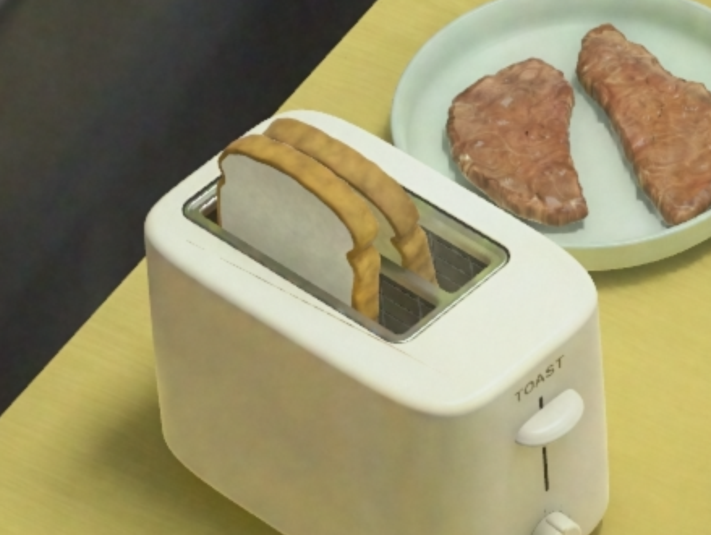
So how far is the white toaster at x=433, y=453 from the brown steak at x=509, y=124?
1.2 ft.

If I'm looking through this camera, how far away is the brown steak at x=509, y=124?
9.5 ft.

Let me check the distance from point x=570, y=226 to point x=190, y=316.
1.0 ft.

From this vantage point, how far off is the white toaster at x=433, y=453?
8.4 ft.

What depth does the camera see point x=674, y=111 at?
9.5 ft.

